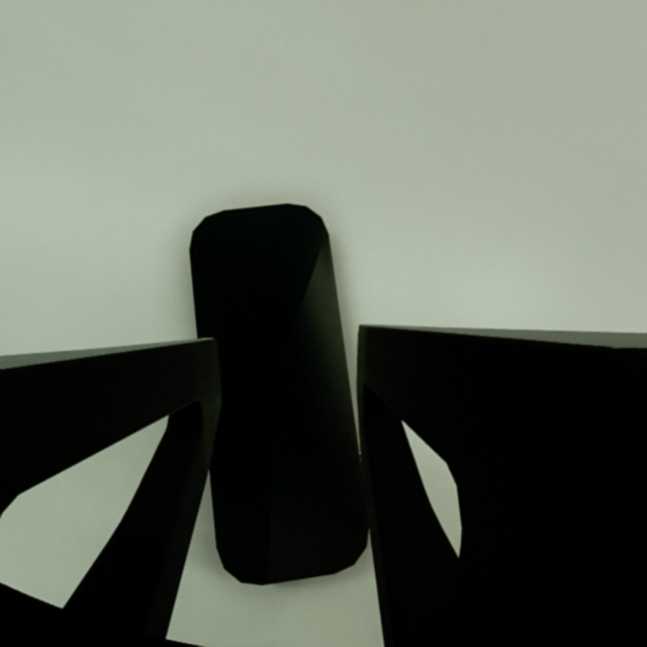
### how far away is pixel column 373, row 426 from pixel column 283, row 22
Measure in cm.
16.3

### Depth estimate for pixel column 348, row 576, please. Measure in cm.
14.5

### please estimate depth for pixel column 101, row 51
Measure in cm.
17.2

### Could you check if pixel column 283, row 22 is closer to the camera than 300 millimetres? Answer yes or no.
yes

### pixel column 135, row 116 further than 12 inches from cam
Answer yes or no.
no

